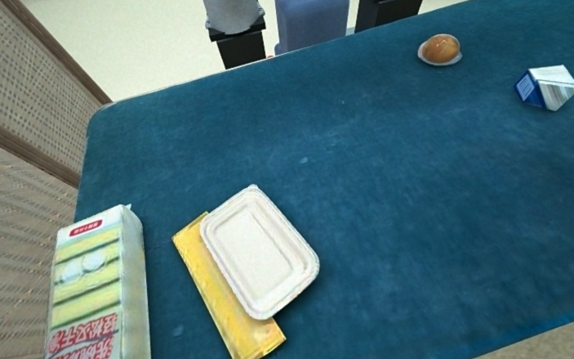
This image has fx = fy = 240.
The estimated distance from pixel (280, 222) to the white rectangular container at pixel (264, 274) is 82 millimetres.
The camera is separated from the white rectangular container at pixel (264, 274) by 357 millimetres.
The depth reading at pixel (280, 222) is 392 millimetres.
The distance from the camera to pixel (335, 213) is 425 millimetres.
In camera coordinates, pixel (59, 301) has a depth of 319 millimetres.
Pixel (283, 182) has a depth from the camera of 463 millimetres.
